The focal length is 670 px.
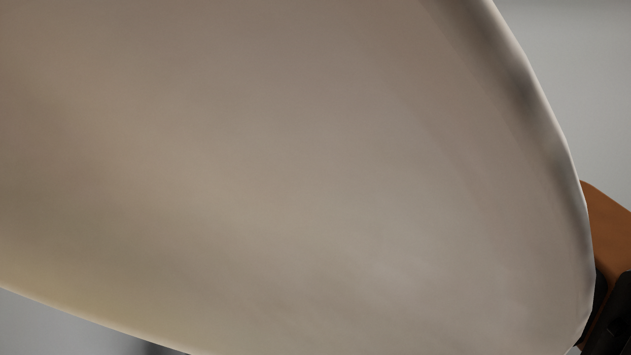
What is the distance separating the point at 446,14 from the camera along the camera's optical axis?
0.049 meters

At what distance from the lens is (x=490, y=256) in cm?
8.8

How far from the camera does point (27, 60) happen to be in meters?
0.126

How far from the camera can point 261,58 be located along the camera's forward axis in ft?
0.231

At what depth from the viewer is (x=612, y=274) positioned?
0.127m

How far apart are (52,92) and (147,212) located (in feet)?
0.156

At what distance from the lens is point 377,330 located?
0.155m

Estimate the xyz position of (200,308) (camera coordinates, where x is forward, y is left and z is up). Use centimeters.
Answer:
(21.8, 3.7, -4.3)

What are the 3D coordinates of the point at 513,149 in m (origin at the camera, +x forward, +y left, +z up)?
(0.060, -0.018, 0.003)

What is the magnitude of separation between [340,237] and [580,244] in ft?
0.160

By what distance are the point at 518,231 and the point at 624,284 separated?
0.198 ft

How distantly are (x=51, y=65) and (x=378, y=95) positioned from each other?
0.078 m

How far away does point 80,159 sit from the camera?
0.170m

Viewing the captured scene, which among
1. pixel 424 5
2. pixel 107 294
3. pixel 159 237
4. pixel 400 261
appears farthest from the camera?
pixel 107 294

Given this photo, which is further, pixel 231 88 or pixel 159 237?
pixel 159 237

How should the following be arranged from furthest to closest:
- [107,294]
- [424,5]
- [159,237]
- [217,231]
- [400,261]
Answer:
[107,294]
[159,237]
[217,231]
[400,261]
[424,5]

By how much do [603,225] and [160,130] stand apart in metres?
0.090

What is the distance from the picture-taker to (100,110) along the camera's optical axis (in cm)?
13.0

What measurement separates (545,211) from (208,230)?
10.7cm

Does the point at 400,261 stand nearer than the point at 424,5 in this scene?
No

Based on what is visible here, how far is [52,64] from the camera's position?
0.119m

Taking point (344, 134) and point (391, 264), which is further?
point (391, 264)

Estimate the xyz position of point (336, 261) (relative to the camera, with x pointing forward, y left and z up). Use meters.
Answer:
(0.130, -0.004, -0.016)
